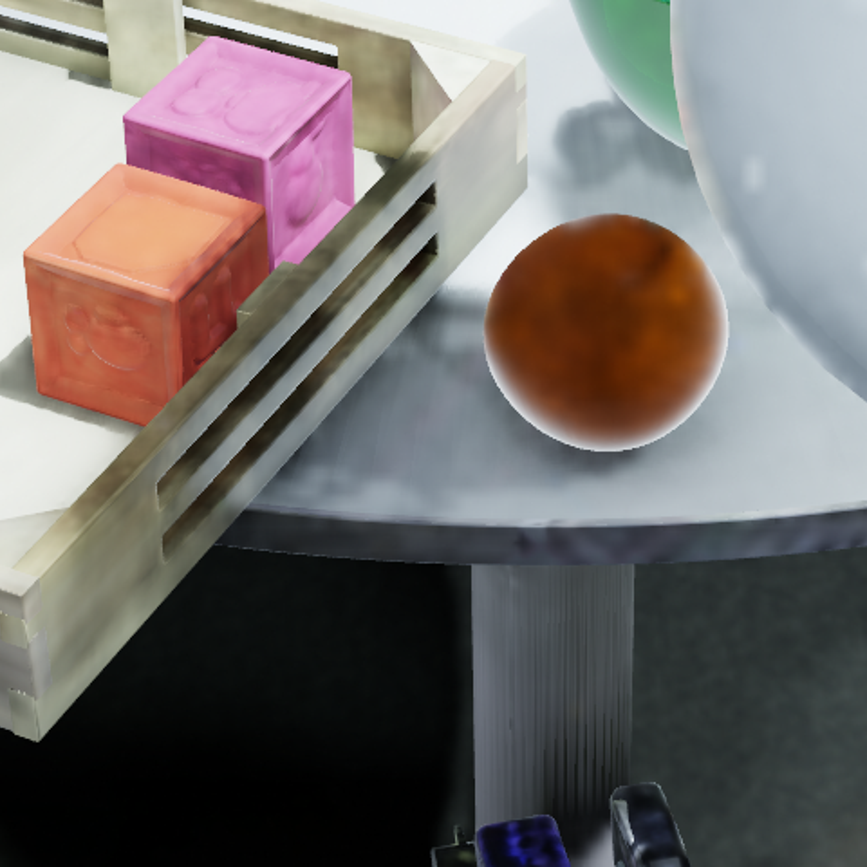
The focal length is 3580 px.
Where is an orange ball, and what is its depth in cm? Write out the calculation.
Location: (584, 336)
Edge pixels: (522, 416), (691, 247)
Size in the image = √((691 − 522)² + (416 − 247)²) = 239 px
Real size ≈ 7.1 cm
Depth = focal length × real size ÷ size in the image = 3580 × 7.1 ÷ 239 = 106.4 cm
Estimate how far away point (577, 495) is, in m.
1.062
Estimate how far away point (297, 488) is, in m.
1.063
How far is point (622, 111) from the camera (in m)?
1.229
